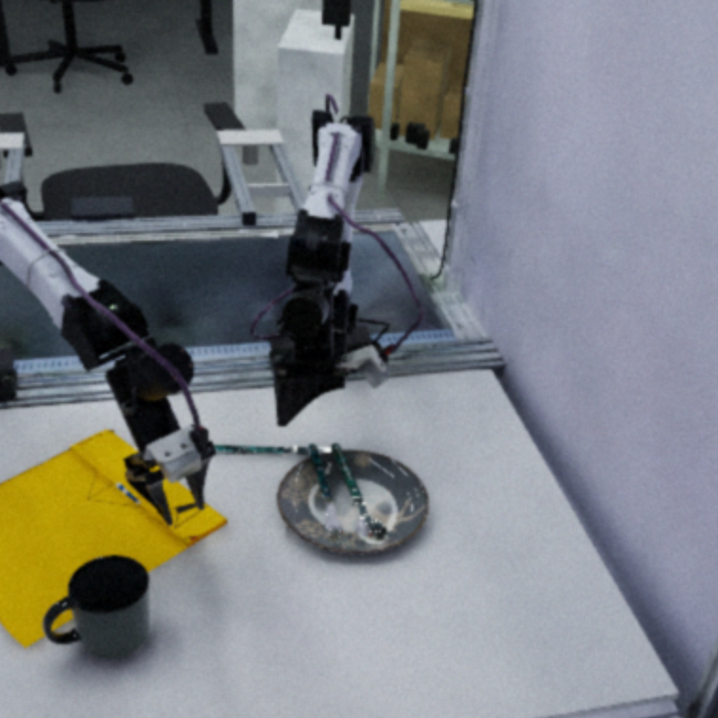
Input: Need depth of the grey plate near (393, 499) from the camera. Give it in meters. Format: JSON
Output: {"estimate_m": 1.40}
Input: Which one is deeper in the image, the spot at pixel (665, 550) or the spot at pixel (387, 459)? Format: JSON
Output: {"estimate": "spot at pixel (387, 459)"}
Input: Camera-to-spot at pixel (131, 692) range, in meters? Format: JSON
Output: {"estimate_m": 1.11}
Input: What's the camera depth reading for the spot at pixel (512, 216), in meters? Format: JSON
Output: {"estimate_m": 1.65}
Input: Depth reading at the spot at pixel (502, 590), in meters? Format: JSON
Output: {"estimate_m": 1.27}
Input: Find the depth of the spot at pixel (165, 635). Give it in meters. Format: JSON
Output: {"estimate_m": 1.18}
